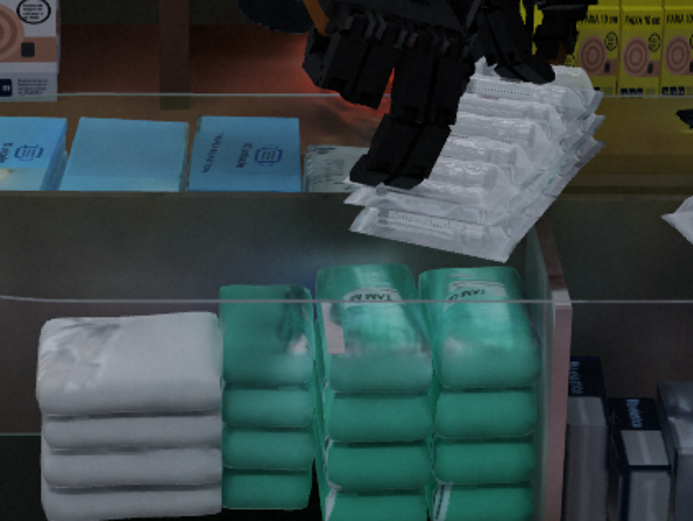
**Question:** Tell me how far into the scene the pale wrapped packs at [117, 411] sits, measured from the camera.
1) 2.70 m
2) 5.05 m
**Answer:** 1

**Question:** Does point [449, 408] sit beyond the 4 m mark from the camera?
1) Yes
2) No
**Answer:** 2

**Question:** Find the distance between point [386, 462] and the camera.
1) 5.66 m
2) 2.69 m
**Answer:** 2

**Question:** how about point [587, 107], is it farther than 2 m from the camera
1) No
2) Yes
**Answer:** 2

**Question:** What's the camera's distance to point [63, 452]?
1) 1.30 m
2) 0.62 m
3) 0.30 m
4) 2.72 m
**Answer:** 4

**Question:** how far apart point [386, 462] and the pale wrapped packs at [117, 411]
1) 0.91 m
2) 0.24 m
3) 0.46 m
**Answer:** 2

